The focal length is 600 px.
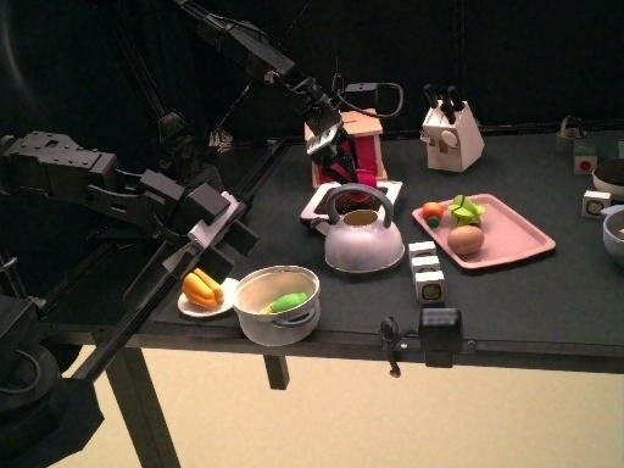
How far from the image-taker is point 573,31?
121.2 cm

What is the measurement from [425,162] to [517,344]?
1.986ft

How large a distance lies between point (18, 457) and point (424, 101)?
106.3cm

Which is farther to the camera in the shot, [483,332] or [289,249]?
[289,249]

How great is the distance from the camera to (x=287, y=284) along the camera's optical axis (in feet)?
2.756

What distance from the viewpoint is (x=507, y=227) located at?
37.52 inches

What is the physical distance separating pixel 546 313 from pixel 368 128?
1.757 ft

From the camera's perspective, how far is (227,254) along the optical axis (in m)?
1.010

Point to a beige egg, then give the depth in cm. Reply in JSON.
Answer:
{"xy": [464, 235], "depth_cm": 87.5}

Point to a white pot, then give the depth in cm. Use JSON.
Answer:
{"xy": [274, 282], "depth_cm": 83.9}

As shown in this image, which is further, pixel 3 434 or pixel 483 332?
pixel 483 332

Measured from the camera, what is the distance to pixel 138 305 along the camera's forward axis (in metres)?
0.592

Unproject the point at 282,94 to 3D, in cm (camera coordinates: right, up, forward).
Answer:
(-4.6, 21.5, 92.5)

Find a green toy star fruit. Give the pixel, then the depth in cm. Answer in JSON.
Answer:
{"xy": [461, 215], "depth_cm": 94.9}

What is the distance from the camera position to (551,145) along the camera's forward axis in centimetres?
123.4

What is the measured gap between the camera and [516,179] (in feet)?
3.648

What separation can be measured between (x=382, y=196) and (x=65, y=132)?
57.5cm

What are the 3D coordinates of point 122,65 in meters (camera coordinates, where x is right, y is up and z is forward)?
(-0.311, 0.277, 0.983)

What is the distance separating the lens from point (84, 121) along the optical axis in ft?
3.635

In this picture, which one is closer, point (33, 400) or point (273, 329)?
point (33, 400)

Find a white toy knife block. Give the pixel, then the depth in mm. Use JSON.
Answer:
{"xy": [435, 161], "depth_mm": 1188}
